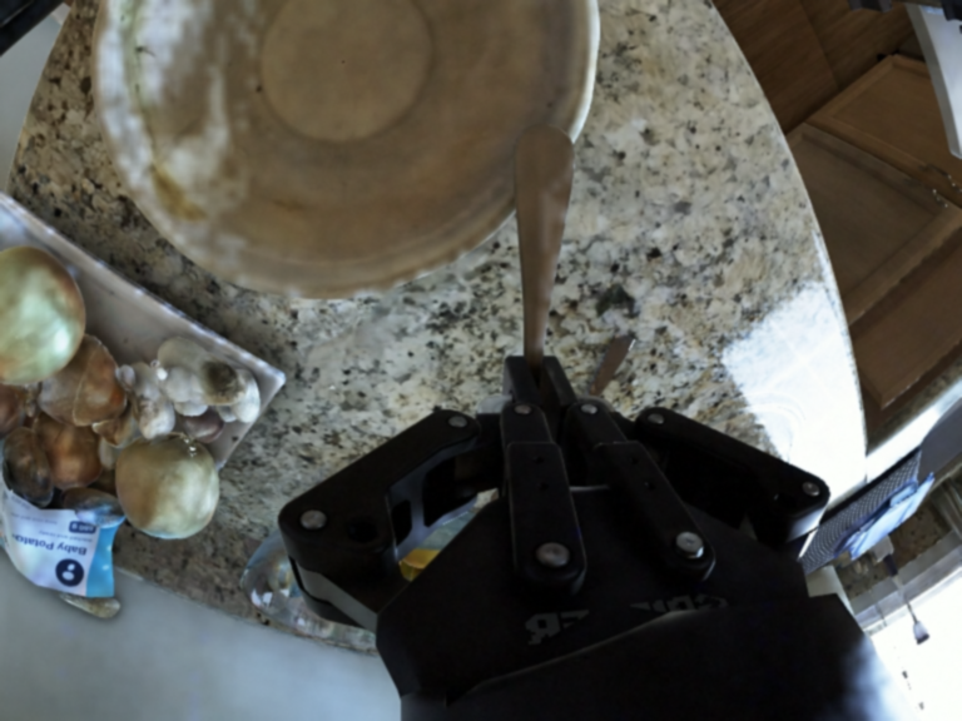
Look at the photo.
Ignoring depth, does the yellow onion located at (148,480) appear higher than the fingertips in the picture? No.
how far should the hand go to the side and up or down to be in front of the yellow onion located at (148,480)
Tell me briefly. 255 mm left and 114 mm down.
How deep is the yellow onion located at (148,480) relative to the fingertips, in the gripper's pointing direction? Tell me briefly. 76 mm from the fingertips.
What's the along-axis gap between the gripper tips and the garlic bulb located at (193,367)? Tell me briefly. About 95 mm, forward only.
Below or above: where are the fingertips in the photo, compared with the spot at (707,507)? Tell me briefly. The fingertips appear above the spot at (707,507) in the photo.
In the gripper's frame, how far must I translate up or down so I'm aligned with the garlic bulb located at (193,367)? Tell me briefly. The gripper should go 33 mm down.
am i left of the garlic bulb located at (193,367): no
